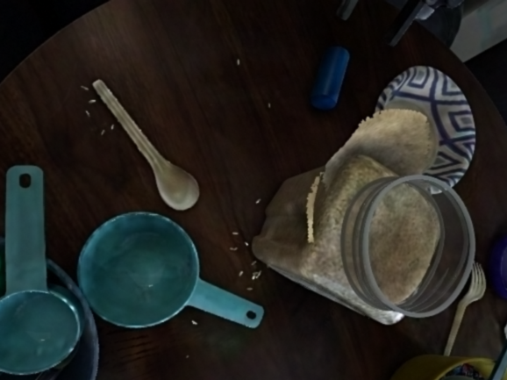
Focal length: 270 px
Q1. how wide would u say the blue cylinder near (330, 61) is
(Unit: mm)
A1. 28

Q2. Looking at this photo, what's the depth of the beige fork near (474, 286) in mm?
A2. 361

